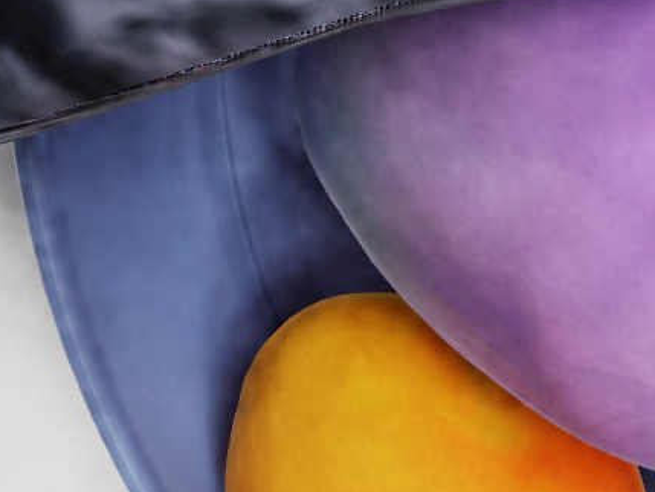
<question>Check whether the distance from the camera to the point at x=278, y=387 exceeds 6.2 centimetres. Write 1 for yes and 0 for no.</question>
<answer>1</answer>
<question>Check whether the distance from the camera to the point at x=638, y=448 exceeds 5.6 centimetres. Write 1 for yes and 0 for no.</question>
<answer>1</answer>
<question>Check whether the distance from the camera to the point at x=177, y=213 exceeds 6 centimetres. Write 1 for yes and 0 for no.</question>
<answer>1</answer>
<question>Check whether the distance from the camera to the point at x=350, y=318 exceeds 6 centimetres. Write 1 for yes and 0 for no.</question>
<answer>1</answer>
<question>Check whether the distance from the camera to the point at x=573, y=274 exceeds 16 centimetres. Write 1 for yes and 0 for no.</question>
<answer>0</answer>
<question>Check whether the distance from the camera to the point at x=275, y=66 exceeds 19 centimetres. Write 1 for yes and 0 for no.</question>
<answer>0</answer>
